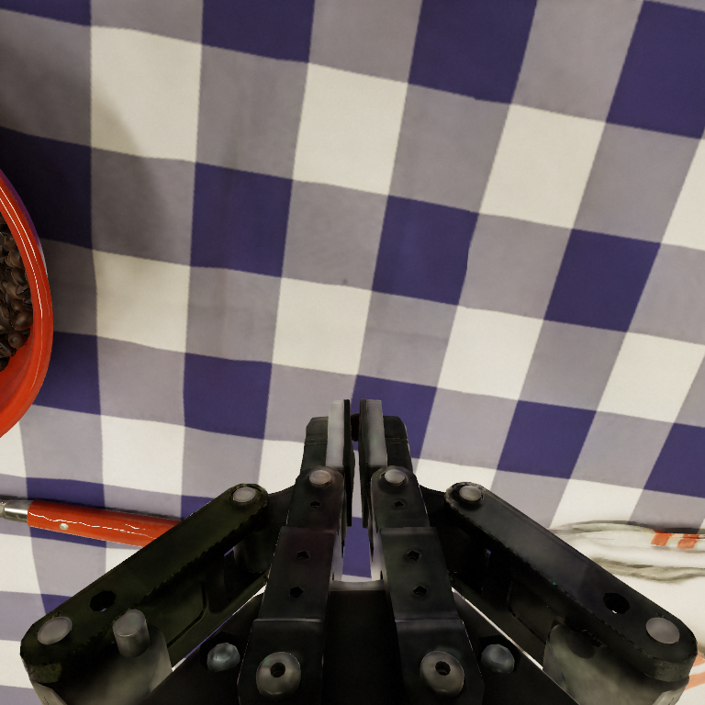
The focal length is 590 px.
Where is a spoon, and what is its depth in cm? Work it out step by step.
Position in the image: (140, 534)
Endpoints: (86, 536), (90, 507)
Apparent size = sqrt((90 - 86)**2 + (536 - 507)**2) = 29 px
Actual size ~ 1.5 cm
Depth = focal length * actual size / apparent size = 590 * 1.5 / 29 = 30.5 cm
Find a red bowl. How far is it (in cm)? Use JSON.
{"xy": [24, 383], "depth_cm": 22.5}
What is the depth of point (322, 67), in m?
0.23
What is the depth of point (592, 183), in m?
0.25
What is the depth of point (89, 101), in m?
0.23
